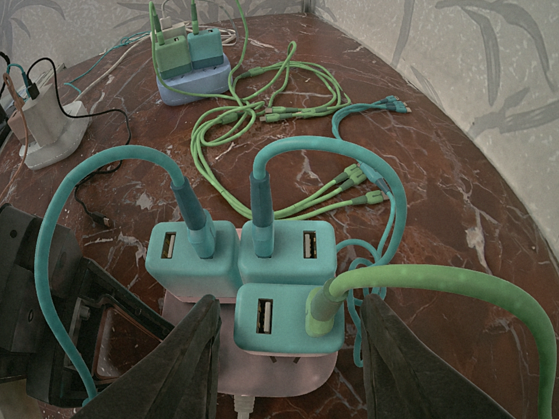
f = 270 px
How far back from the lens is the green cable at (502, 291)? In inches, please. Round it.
1 inch
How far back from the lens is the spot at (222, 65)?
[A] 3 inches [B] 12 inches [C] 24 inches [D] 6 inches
B
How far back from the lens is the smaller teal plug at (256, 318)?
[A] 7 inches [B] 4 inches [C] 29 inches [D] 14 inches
B
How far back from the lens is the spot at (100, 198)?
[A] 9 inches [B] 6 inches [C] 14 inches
A
